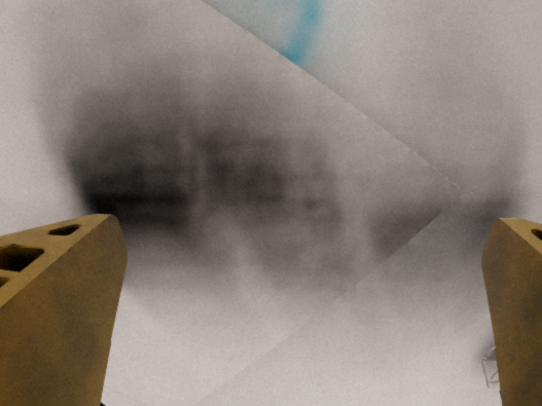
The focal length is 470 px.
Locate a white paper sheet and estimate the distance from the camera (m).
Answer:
(260,220), 0.108 m

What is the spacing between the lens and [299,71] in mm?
85

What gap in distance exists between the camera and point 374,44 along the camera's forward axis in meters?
0.082

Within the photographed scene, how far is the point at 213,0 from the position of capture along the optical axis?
3.09 inches

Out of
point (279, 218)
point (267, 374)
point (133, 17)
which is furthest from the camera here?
point (267, 374)

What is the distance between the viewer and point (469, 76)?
0.274ft

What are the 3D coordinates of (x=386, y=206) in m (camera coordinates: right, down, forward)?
(0.026, 0.001, 0.103)

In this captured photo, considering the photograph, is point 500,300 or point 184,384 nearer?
point 500,300

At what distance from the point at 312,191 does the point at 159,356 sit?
85 mm

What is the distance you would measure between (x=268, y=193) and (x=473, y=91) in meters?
0.049

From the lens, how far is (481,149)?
0.307ft

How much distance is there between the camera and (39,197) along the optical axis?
110 millimetres

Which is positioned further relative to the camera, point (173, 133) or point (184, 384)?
point (184, 384)

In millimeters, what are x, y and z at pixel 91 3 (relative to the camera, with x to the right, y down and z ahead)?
(-35, -37, 78)

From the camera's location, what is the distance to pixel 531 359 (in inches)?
2.90

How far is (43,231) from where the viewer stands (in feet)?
0.280

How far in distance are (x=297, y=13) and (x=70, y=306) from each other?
0.068m

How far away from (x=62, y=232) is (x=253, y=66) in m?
0.051
